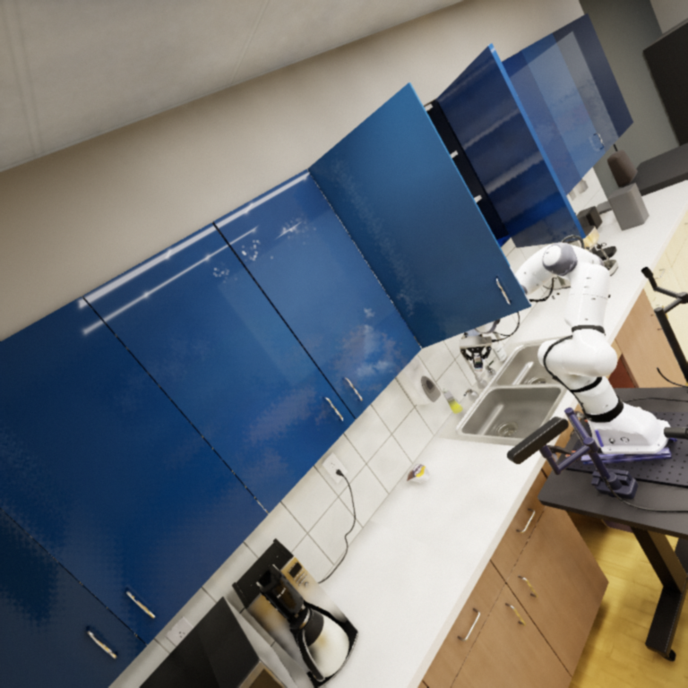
the steel coffee carafe at (321,659) camera depth: 1.33 m
nearer of pixel (110,366) and the cabinet door at (503,128): pixel (110,366)
depth to the cupboard door at (114,468): 1.09 m
proximity winner pixel (472,174) vs pixel (569,212): pixel (569,212)
measured depth of pixel (566,477): 1.45 m
